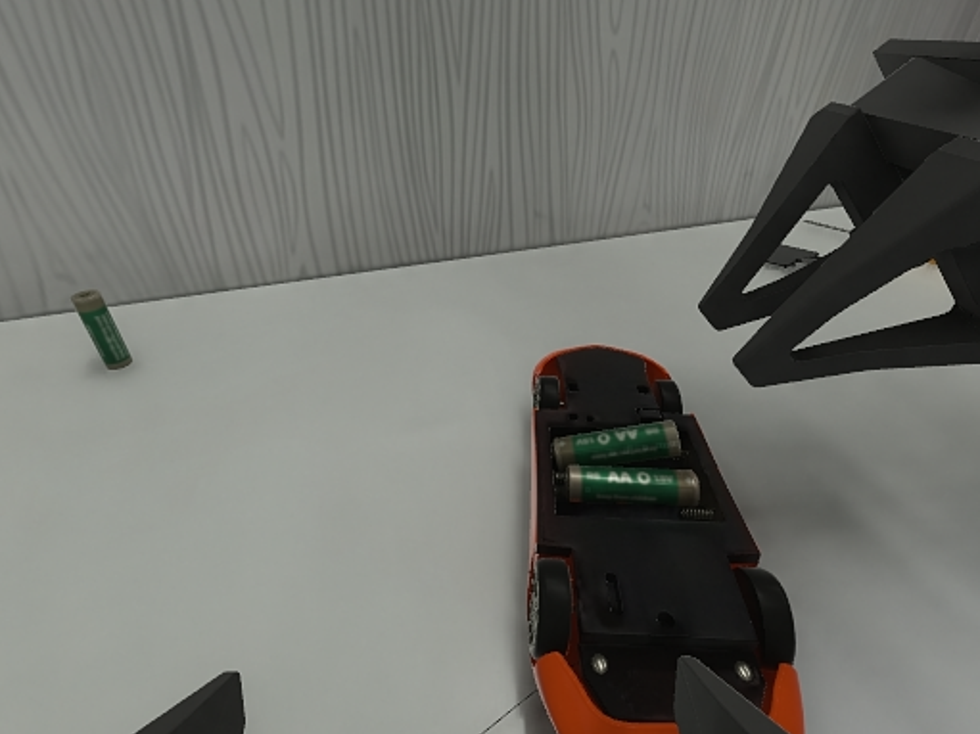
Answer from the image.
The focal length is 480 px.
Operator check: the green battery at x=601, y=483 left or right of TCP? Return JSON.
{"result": "right"}
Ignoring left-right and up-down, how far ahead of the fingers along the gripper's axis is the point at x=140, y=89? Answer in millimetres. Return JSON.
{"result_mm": 261}
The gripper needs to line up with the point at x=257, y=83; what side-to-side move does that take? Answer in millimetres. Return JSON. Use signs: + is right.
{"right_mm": -158}
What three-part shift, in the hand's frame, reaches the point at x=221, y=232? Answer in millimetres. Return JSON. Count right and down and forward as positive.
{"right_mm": -204, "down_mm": -101, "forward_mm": 300}
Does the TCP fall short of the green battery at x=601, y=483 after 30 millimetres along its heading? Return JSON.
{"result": true}
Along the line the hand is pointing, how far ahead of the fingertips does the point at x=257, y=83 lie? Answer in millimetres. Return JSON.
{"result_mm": 284}
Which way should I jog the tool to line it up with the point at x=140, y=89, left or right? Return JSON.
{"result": "left"}
